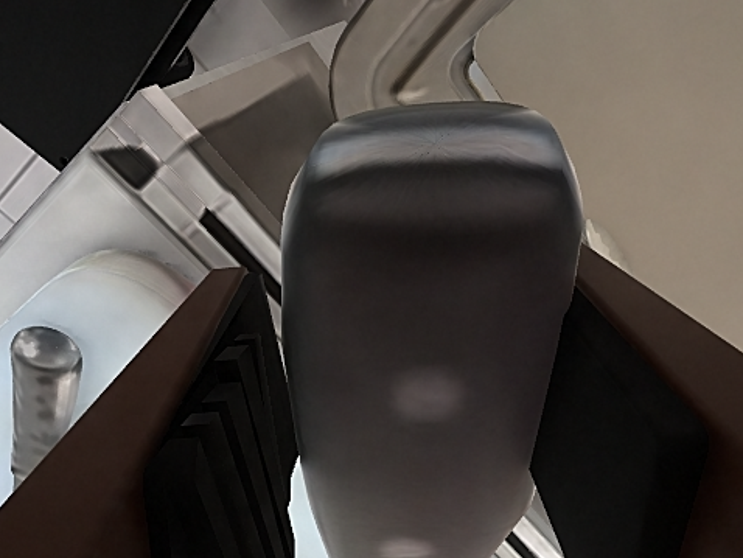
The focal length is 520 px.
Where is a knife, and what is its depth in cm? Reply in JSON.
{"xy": [392, 232], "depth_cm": 3.9}
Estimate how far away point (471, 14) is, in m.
0.319
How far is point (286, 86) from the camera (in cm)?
37.6
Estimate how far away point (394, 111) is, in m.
0.044
